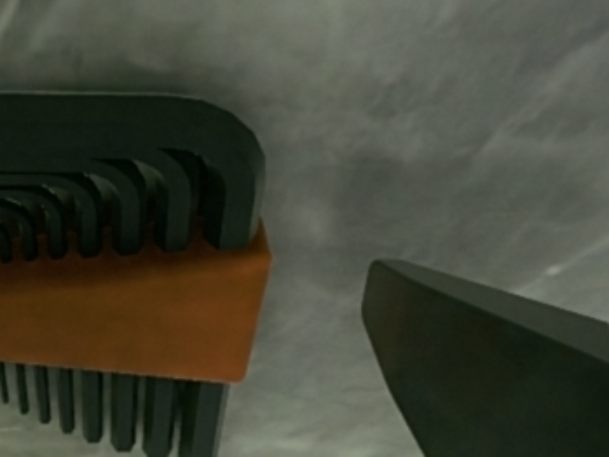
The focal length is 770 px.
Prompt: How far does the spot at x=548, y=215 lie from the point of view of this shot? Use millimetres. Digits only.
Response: 144

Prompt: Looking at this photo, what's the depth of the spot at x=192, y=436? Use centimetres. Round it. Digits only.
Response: 16

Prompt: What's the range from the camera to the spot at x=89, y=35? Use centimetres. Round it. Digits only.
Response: 10

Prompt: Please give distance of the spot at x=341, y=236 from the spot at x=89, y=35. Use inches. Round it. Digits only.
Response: 2

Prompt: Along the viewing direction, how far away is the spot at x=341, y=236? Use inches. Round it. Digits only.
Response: 5

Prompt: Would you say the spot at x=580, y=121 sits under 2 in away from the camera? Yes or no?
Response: No.

